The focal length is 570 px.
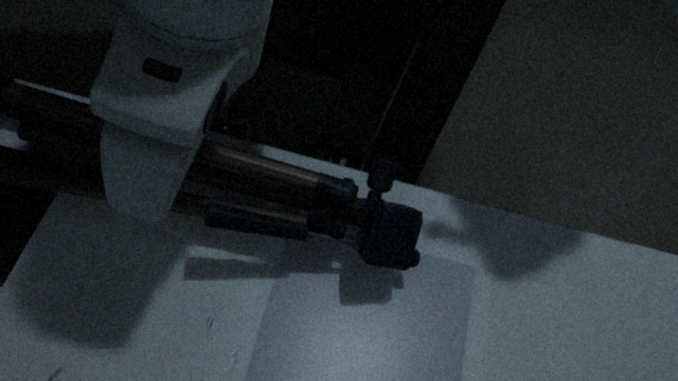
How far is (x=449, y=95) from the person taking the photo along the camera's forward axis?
1137mm

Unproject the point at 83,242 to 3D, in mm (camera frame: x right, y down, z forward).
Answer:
(-217, 45, 481)

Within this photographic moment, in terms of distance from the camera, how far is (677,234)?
1.574 metres

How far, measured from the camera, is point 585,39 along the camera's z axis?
2.002 m

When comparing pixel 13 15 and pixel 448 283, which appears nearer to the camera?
pixel 448 283

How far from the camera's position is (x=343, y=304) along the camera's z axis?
490 mm

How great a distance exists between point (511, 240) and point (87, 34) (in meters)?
1.468

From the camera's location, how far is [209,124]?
0.336 m

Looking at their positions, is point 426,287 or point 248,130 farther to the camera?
point 248,130

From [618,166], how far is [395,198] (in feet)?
4.471

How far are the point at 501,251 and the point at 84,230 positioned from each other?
0.382m

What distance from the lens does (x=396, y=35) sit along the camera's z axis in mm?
964

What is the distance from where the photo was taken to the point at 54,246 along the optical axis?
0.475 metres

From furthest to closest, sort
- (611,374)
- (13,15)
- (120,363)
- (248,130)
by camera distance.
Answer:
(13,15) → (248,130) → (611,374) → (120,363)

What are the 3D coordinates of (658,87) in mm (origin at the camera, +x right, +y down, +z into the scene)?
(1085, -351, 1923)

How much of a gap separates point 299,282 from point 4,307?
0.232 m

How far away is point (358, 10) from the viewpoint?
117.3 centimetres
